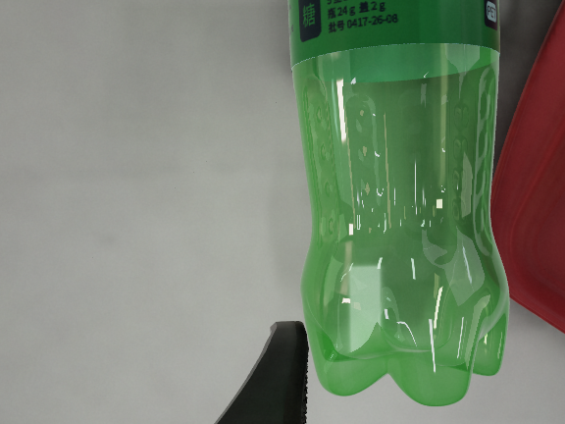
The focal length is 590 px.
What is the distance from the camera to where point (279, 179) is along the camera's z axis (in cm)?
21.2

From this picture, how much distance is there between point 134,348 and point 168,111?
0.280 feet

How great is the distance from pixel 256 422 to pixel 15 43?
17.2 centimetres

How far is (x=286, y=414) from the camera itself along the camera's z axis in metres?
0.083

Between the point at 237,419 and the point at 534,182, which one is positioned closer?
the point at 237,419

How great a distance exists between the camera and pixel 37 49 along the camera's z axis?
20.3 centimetres

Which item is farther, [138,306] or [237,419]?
[138,306]

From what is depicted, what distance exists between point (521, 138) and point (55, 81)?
15.9cm

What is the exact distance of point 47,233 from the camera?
0.682 feet

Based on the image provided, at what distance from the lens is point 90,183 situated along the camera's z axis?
0.208 meters

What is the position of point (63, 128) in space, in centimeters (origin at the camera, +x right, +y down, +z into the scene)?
(-7.5, -2.9, 20.5)

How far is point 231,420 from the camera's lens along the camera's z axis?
8.2 cm

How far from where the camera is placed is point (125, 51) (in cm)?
20.5

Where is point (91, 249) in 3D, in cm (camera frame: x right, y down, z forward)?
(-6.7, 1.3, 20.9)

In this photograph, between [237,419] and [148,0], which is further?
[148,0]

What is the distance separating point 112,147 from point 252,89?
0.053 metres

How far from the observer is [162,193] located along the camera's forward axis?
21.0cm
